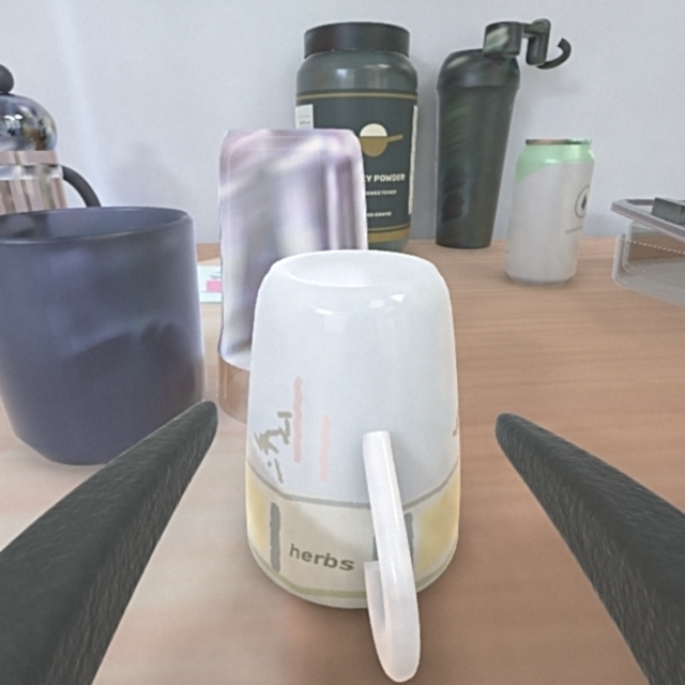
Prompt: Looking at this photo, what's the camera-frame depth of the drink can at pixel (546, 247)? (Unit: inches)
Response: Looks like 16.3 in.

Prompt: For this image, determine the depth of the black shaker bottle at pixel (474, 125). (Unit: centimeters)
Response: It's roughly 52.3 cm from the lens.

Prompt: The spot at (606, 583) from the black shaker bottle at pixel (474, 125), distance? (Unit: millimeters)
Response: Around 527 mm, point to point.

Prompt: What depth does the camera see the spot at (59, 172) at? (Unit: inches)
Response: Approximately 17.8 in.

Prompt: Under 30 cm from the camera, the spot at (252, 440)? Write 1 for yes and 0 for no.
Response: 1

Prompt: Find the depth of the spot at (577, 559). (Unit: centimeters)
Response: Roughly 9.8 cm from the viewpoint.

